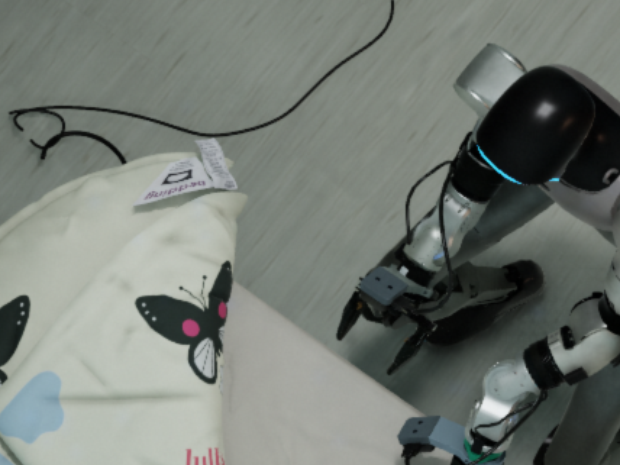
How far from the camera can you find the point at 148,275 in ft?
14.93

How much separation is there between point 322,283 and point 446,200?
0.64m

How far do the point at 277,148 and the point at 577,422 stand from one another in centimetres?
83.2

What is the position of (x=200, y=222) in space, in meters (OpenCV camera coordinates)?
(-0.147, -0.014, 4.612)

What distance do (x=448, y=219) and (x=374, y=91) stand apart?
0.74 metres

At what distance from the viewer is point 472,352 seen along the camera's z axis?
16.744 feet

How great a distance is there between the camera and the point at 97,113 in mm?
5267

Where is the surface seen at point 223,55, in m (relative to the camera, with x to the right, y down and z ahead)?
(-0.133, -0.272, 5.289)

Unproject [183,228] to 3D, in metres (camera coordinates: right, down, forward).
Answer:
(-0.169, -0.006, 4.595)

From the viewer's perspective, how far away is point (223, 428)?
459.8cm

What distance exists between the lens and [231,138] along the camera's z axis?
17.196 feet

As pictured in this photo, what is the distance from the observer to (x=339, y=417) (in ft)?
15.07

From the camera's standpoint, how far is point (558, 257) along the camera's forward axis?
5.15 meters

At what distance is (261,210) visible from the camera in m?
5.20

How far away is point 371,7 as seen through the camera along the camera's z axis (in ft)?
17.40

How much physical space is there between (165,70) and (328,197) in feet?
1.08
